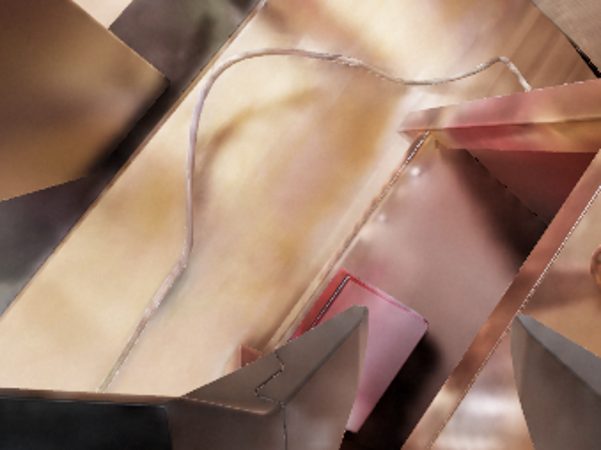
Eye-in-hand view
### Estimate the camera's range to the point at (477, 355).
The depth is 203mm.

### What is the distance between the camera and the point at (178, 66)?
Its depth is about 433mm.

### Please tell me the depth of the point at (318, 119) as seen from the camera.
Looks like 572mm.

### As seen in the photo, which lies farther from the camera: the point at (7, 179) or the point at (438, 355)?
The point at (438, 355) is further.

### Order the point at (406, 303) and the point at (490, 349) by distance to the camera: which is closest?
That would be the point at (490, 349).

